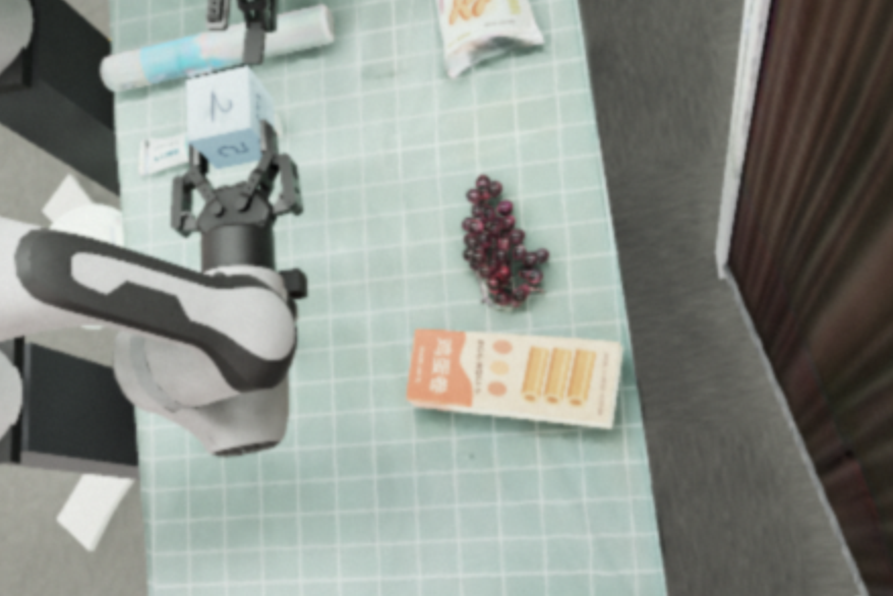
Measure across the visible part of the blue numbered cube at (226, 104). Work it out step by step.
True size: about 9.6 cm
Edges: (220, 71), (239, 164)
Size in pixels = sqrt((239 - 220)^2 + (164 - 71)^2) = 95 px
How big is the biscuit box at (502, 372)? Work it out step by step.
True size: about 22.0 cm
Edges: (411, 362), (617, 385)
Size in pixels = sqrt((617 - 411)^2 + (385 - 362)^2) = 207 px
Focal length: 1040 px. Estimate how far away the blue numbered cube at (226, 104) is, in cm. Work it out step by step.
Distance = focal length * true size / size in pixels = 1040 * 9.6 / 95 = 105.1 cm
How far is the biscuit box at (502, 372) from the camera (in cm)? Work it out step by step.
Distance = focal length * true size / size in pixels = 1040 * 22.0 / 207 = 110.5 cm
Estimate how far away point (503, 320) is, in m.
1.160
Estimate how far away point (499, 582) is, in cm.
112.2
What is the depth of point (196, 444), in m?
1.243
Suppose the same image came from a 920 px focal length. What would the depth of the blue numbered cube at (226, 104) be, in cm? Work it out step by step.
Distance = focal length * true size / size in pixels = 920 * 9.6 / 95 = 93.0 cm
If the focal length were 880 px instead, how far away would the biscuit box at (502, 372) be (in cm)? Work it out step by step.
Distance = focal length * true size / size in pixels = 880 * 22.0 / 207 = 93.5 cm
